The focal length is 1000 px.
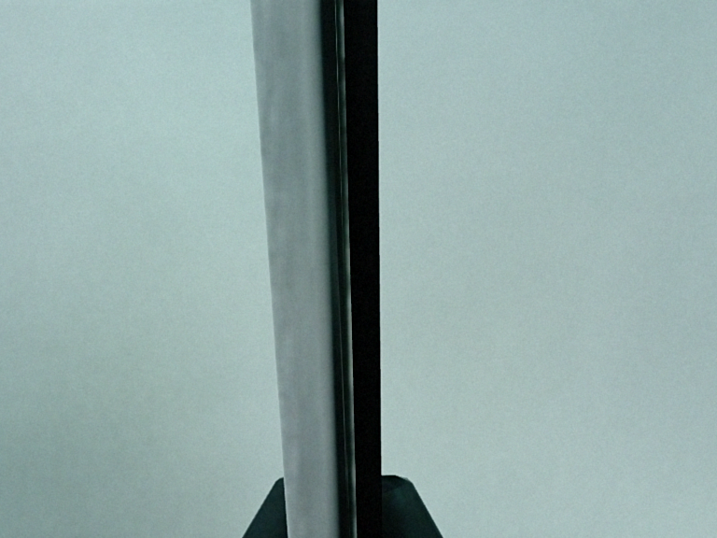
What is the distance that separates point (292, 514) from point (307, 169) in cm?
2.4

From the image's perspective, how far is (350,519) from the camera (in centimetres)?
6.3

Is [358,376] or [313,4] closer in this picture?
[313,4]

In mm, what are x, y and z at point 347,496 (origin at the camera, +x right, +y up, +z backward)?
(-1, -14, -62)

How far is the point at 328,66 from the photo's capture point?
1.89 inches

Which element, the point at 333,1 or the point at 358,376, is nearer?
the point at 333,1

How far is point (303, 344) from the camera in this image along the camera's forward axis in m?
0.06

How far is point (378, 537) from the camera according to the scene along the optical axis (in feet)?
0.25

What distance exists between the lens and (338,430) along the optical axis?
59 mm

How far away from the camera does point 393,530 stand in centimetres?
8.8

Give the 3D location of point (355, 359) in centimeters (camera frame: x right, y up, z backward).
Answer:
(0.0, -0.6, -6.7)

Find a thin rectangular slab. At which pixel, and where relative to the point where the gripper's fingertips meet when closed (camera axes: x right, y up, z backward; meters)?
(305, 207), offset (0.000, 0.030, 0.050)

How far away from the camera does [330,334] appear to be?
5.6 cm

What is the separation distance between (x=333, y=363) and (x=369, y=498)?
2.1cm

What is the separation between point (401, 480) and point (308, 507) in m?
0.04

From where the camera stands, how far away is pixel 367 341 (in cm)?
6.7
